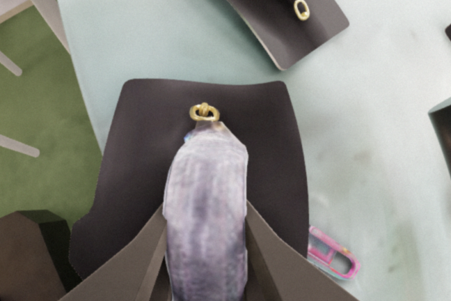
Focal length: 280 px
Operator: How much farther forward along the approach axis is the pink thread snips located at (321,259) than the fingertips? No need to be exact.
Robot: Close to 5cm.
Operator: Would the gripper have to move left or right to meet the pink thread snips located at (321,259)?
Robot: right
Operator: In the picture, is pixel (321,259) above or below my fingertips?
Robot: Pixel (321,259) appears below the fingertips in the picture.
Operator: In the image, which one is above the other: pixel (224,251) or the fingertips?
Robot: The fingertips appear above pixel (224,251) in the image.
